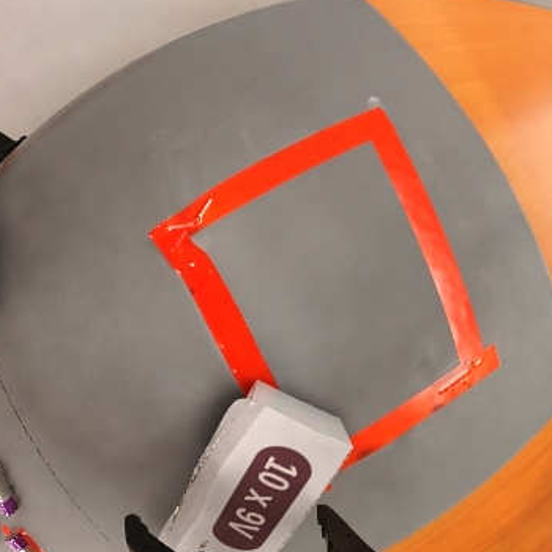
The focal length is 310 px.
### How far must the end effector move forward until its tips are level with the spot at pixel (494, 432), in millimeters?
39 mm

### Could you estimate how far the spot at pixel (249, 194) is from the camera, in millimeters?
163 mm

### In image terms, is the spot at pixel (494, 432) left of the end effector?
Nope

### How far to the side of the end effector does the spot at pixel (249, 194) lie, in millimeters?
21 mm to the left

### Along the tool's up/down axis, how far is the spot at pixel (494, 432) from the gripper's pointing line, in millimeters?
16 mm up

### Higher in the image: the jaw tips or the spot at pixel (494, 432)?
The spot at pixel (494, 432)

